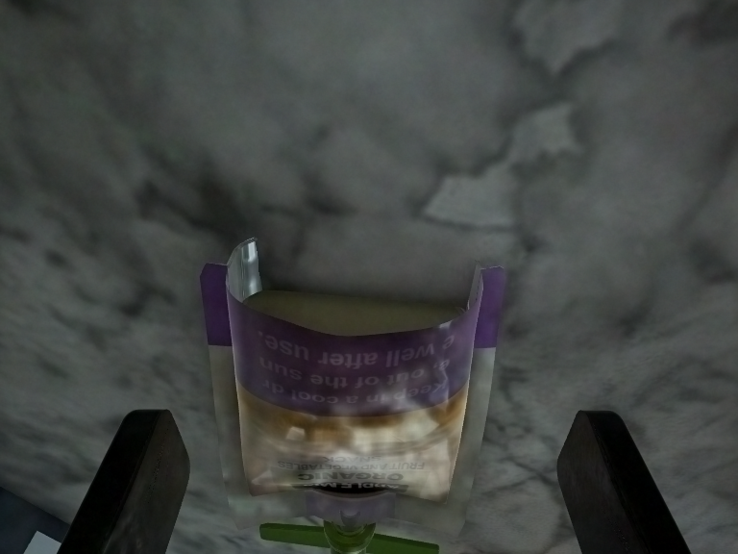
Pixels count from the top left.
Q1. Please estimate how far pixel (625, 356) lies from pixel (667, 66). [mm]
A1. The distance is about 70 mm.

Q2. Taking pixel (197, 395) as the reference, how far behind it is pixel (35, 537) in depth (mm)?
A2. Approximately 54 mm.

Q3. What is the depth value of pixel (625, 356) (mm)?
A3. 122 mm.

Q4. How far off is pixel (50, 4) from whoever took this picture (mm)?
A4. 83 mm, roughly.

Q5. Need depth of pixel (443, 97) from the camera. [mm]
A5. Roughly 87 mm from the viewpoint.

